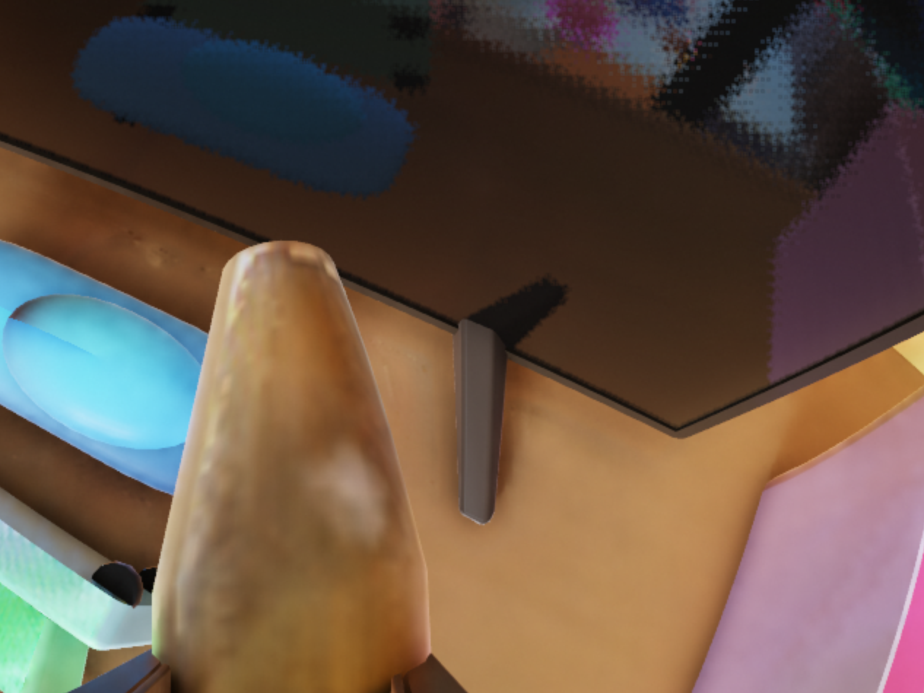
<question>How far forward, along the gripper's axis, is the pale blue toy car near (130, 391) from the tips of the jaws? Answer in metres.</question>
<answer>About 0.101 metres.</answer>
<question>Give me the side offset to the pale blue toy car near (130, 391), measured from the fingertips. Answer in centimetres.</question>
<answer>5.3 centimetres to the left.</answer>
